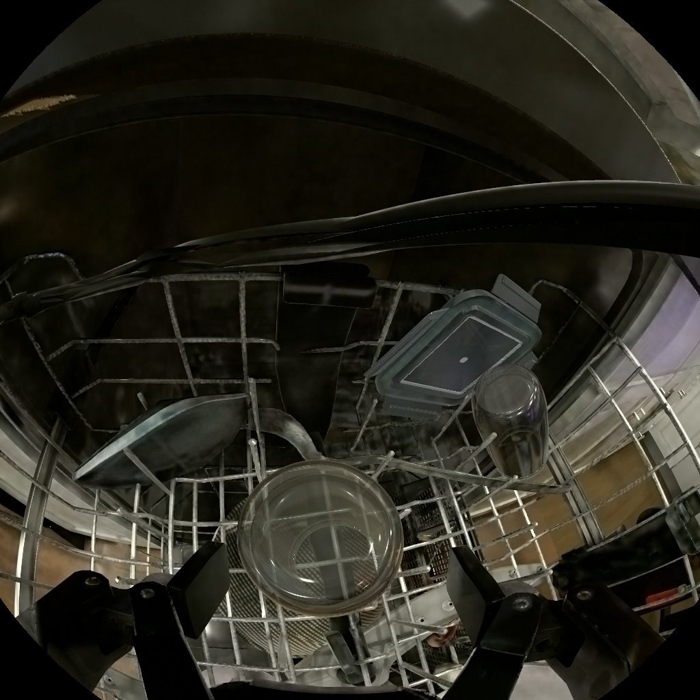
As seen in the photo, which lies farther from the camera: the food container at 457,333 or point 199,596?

The food container at 457,333 is further away.

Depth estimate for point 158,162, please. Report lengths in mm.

Around 381 mm.

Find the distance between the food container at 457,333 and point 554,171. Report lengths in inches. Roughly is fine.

I'd say 6 in.

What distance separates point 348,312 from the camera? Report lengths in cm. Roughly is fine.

It's roughly 23 cm from the lens.

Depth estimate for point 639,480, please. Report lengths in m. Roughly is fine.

About 0.15 m from the camera.

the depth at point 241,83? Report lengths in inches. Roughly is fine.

3 in from the camera.

